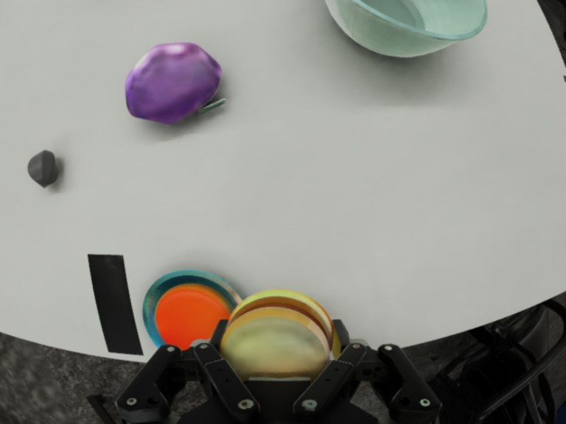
From the camera's viewpoint, the closer of the purple toy at <190, 79> and the spot at <217, 222> is the purple toy at <190, 79>.
The depth of the grey toy at <46, 172> is 207 mm.
Measured from the camera, the spot at <353, 300> is 235 mm away.
From the viewpoint of this photo, the spot at <351, 199> is 235 mm away.
The camera depth at the spot at <71, 39> is 234 mm.
